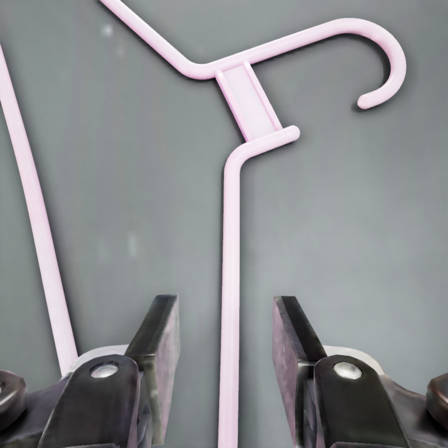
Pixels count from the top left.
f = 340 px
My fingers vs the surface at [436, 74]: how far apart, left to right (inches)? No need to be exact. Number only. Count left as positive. -4
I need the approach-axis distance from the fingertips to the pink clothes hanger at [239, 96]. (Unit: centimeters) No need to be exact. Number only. 7
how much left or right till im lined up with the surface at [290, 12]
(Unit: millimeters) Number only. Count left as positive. -36
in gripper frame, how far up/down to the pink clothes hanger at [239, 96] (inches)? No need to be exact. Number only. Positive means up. 3
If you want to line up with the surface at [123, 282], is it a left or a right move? left
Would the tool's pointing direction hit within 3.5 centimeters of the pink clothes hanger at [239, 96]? No
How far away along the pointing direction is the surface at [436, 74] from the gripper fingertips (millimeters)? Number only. 87
